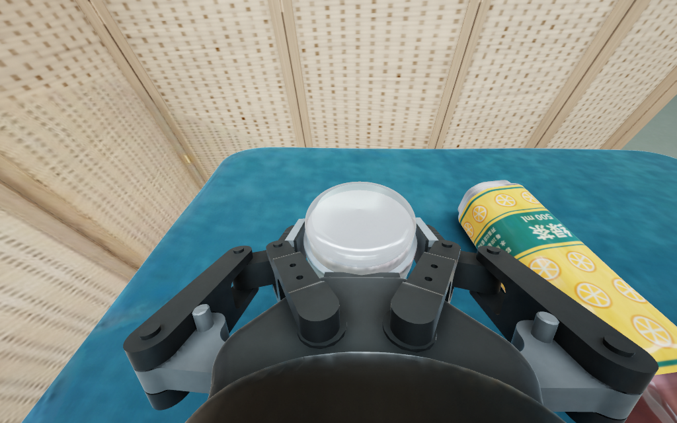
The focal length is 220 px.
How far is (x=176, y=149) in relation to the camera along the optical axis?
84.0 cm

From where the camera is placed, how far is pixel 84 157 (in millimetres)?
523

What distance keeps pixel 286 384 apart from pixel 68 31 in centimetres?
92.4

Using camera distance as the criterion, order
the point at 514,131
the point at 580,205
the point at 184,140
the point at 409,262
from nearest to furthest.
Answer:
the point at 409,262
the point at 580,205
the point at 514,131
the point at 184,140

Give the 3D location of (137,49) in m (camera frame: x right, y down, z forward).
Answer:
(-0.595, -0.479, 0.639)

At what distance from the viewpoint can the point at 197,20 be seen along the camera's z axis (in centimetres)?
59.1

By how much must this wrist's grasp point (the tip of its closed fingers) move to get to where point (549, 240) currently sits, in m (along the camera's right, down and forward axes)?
(0.141, 0.008, 0.003)

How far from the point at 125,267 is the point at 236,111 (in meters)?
0.591

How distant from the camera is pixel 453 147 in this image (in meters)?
0.797

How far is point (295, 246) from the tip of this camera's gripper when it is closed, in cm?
5.2

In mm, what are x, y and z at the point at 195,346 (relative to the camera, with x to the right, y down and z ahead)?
(-44, 42, 67)

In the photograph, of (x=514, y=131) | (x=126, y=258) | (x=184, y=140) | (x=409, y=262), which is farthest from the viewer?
(x=184, y=140)

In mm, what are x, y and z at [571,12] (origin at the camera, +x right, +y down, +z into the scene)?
(581, -495, 537)

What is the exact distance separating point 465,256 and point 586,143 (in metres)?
1.282

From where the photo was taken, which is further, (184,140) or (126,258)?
(184,140)

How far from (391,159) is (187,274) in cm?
30.3

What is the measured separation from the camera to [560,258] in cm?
14.8

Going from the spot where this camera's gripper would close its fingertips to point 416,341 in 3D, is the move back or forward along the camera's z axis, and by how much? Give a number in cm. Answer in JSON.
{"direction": "back", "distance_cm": 10.0}

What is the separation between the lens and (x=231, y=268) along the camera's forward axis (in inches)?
3.69

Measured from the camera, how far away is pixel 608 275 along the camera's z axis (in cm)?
13.9

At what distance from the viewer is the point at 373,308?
0.070m

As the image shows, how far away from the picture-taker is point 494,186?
20.1cm

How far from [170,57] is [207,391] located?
916mm

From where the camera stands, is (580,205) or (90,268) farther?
(90,268)

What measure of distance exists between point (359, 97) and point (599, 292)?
2.395 ft

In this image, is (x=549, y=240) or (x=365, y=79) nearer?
(x=549, y=240)

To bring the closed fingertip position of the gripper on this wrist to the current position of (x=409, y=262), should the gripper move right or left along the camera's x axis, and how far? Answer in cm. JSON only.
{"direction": "right", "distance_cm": 2.5}
